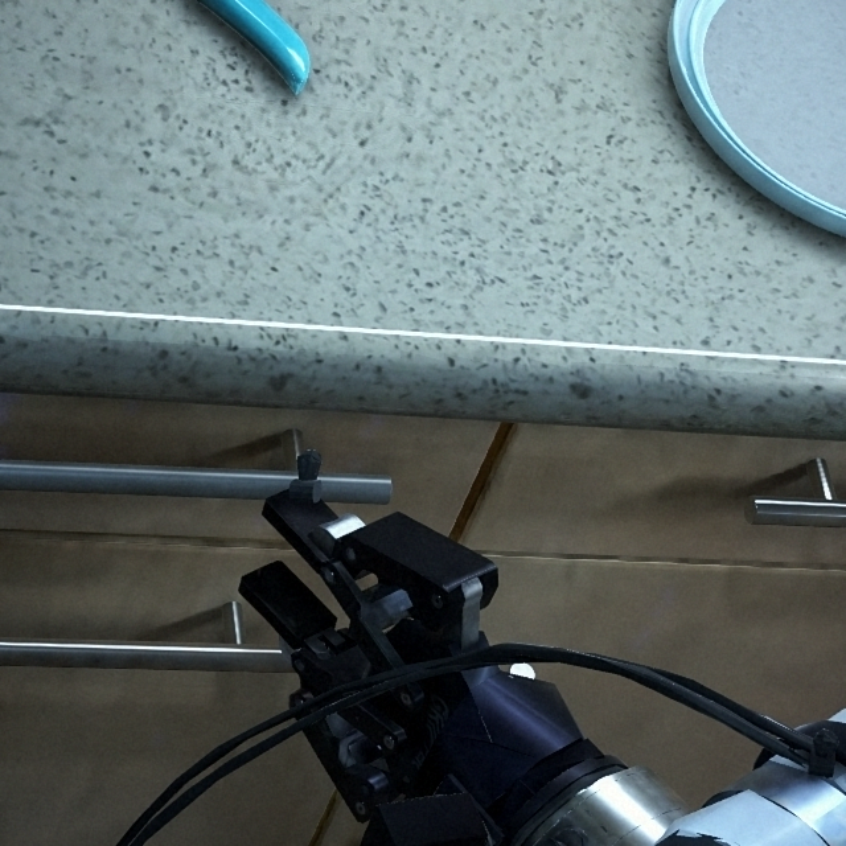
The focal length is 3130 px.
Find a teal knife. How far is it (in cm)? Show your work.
Position in the image: (284, 50)
Opposite edges: (249, 44), (277, 14)
Span in the image = sqrt((277 - 249)^2 + (44 - 14)^2) = 41 px
Physical span ≈ 1.7 cm
Distance from the camera = focal length * physical span / span in the image = 3130 * 1.7 / 41 = 129.8 cm
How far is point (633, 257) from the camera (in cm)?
128.3
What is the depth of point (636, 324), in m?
1.259
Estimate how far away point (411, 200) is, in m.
1.268
